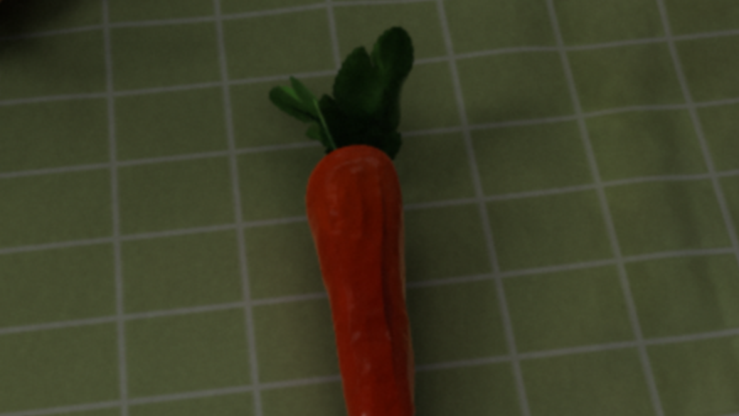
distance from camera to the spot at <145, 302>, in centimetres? 72.7 centimetres
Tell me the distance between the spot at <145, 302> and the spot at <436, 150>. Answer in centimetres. 13.5 centimetres
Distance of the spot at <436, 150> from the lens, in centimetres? 77.6 centimetres
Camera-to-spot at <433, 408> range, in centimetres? 69.1 centimetres
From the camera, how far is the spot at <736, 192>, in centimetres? 75.7 centimetres
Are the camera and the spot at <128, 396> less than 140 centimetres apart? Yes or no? yes
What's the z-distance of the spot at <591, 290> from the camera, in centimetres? 72.5 centimetres
